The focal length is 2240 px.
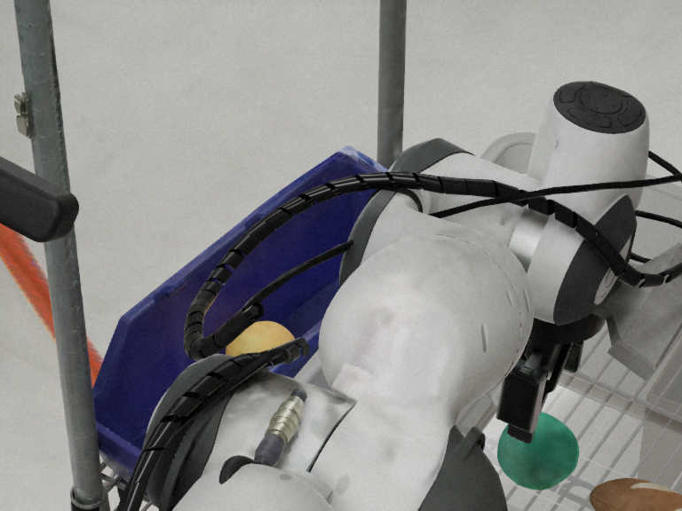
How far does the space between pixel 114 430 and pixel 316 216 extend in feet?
0.93

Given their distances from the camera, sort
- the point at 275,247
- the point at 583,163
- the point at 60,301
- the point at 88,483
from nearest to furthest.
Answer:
the point at 583,163 < the point at 60,301 < the point at 88,483 < the point at 275,247

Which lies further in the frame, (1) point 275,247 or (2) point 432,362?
(1) point 275,247

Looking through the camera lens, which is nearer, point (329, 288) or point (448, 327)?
point (448, 327)

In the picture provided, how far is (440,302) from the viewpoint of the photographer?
129.0 cm

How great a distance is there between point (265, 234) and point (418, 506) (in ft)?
1.11

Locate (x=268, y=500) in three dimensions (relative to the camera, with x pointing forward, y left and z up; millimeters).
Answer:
(1168, 38, -128)

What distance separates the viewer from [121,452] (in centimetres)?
188.5

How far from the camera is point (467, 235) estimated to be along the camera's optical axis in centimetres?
139.0

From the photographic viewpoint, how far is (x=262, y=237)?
1524mm

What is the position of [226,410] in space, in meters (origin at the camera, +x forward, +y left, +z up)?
(1.265, 0.065, -0.088)

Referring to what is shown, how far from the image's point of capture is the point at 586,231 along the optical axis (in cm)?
156.2

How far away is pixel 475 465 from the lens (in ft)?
4.14

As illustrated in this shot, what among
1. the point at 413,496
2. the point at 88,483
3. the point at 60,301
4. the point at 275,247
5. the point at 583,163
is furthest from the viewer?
the point at 275,247

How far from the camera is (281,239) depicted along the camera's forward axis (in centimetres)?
204.3

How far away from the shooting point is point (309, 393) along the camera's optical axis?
1283 millimetres

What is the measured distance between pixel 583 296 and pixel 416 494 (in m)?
0.39

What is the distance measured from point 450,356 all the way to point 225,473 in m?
0.17

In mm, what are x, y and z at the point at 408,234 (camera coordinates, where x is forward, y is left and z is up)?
(1406, -42, 13)

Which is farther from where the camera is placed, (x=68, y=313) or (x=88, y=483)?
(x=88, y=483)

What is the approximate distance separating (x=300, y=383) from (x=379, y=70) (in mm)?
886

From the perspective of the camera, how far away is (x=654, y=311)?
5.651ft

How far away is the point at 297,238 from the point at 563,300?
1.697 ft
